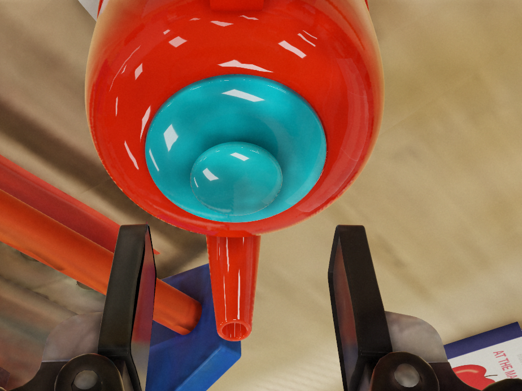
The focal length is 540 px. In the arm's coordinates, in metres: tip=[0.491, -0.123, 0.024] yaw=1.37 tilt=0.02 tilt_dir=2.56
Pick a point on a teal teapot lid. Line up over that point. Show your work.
Teal teapot lid: pixel (238, 131)
Spot straight below the gripper: (241, 188)
Offset right in the image ≈ 0.000 m
Offset up in the image ≈ 0.012 m
Image right, in the arm's axes = (cos(yaw), sin(yaw)) = (cos(1.37), sin(1.37)) = (0.199, 0.980)
Image up, in the arm's axes = (-sin(yaw), cos(yaw)) = (-0.980, 0.199)
Move = offset right · image right + offset up · image up = 0.000 · (0.199, 0.980) + 0.012 · (-0.980, 0.199) = (-0.012, 0.002) m
Target = tip + move = (0.491, -0.123) + (-0.012, 0.002) = (0.479, -0.121) m
Distance to move = √((-0.012)² + 0.002²) = 0.012 m
Already lined up (within 0.02 m)? 0.012 < 0.02, so yes
